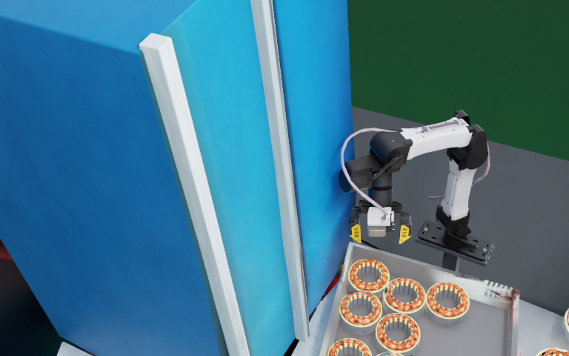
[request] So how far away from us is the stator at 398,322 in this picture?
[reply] 1.68 m
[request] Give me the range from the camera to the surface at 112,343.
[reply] 1.60 m
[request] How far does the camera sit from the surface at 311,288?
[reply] 1.69 m
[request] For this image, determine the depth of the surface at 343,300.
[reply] 1.71 m
